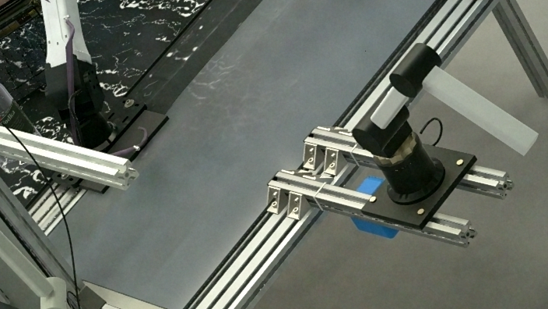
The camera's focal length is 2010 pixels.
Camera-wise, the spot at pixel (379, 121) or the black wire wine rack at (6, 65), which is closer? Comparing how far the spot at pixel (379, 121) and the black wire wine rack at (6, 65) are from the camera, the nearer is the spot at pixel (379, 121).
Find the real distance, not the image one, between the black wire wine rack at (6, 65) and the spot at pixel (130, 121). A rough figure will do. From the black wire wine rack at (6, 65) to the spot at pixel (130, 121) it is 0.4 m.
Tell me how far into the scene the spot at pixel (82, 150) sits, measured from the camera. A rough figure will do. The range from the camera to the spot at pixel (82, 150) is 2.7 m.
